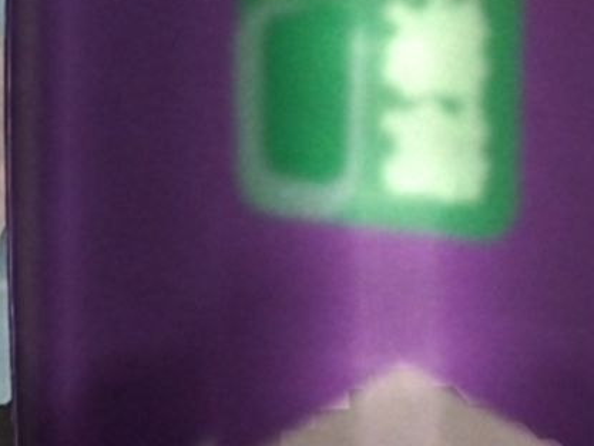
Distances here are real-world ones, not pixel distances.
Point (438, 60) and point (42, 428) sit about 0.044 meters from each other.
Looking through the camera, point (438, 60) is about 0.062 meters away.
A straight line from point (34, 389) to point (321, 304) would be 0.025 meters long.
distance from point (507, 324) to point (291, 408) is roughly 0.019 meters
